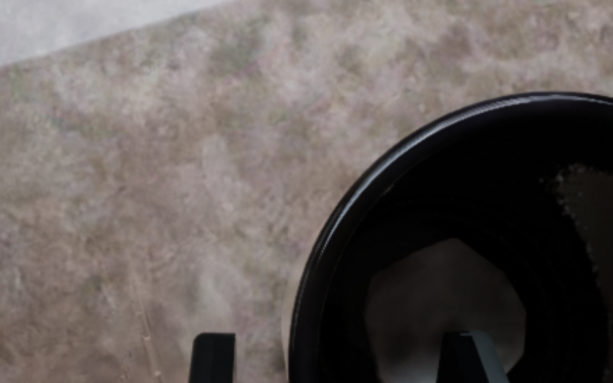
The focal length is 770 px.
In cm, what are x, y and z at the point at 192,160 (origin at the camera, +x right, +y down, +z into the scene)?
(-3.2, -0.9, 21.5)

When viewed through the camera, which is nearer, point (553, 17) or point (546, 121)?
point (546, 121)

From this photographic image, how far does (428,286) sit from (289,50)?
7.7 cm

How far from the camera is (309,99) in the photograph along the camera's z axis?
0.220 m

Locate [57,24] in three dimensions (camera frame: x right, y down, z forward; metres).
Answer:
(-0.071, -0.047, 0.217)

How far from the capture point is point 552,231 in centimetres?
19.3

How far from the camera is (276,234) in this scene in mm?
214

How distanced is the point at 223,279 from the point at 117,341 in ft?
0.110

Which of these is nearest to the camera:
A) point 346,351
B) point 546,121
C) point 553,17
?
point 546,121

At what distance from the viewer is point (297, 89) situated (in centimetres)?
22.0

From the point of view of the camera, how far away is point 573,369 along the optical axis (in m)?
0.201

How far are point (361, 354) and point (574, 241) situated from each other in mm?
61

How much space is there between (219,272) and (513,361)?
0.270 feet

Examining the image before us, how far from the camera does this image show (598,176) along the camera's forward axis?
0.149m

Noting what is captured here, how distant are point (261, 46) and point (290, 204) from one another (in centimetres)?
4.6

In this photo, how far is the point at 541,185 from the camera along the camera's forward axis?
0.170m

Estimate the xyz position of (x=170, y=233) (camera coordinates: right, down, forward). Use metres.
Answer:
(-0.038, 0.012, 0.213)

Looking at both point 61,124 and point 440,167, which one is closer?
point 440,167

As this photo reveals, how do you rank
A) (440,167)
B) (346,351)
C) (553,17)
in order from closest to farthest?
(440,167) < (346,351) < (553,17)

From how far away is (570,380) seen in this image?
201 millimetres

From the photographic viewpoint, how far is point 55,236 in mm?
210

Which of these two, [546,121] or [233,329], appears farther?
[233,329]

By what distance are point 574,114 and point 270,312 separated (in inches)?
4.44
